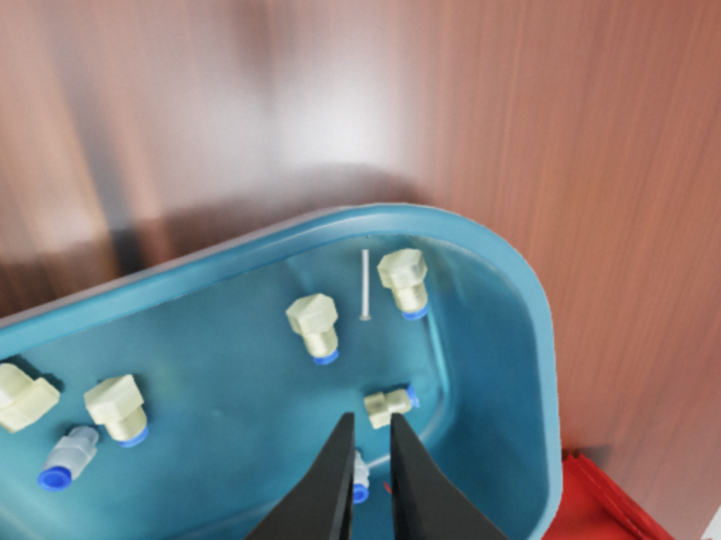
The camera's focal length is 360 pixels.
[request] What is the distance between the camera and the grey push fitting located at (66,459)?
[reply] 5.4 in
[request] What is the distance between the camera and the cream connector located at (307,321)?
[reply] 5.3 in
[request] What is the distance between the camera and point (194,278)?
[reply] 2.9 in
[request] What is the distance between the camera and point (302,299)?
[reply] 5.8 in
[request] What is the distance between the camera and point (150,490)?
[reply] 6.7 in
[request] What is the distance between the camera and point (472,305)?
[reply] 4.9 in
